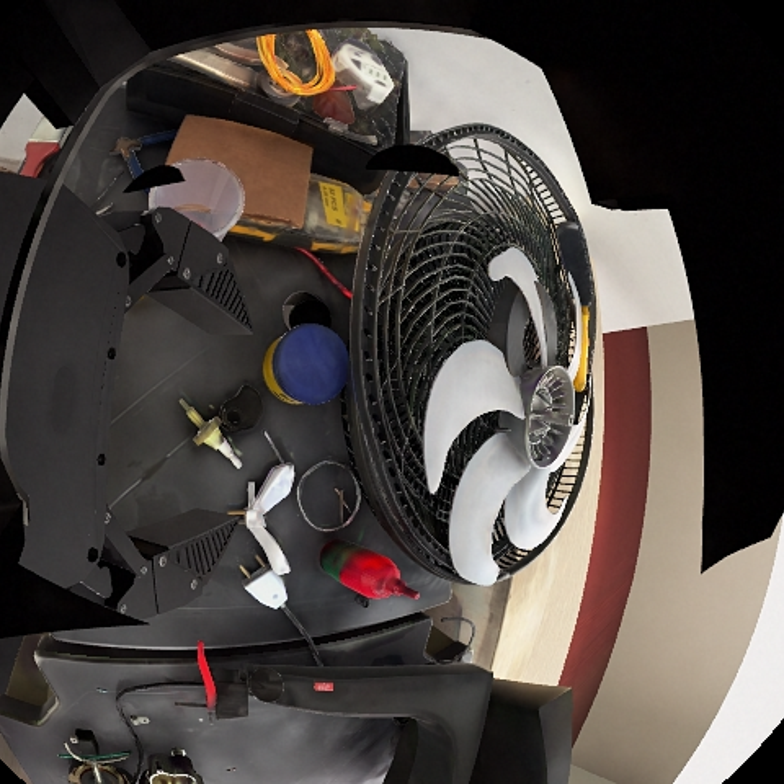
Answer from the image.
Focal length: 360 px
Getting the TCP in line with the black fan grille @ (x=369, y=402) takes 75 millimeters to the right and 18 millimeters up.
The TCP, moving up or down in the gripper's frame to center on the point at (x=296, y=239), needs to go 181 millimeters up.
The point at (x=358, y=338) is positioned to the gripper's right.
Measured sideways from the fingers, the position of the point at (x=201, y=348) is 76 millimeters to the left.
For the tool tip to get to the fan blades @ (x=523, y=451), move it 234 millimeters to the right, 24 millimeters down and 186 millimeters forward.
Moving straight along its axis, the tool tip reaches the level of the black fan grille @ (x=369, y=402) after 55 millimeters.
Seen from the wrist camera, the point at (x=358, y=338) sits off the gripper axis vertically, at 57 millimeters up.
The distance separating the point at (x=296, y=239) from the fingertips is 208 millimeters.
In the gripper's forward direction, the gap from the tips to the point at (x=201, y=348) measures 79 millimeters.
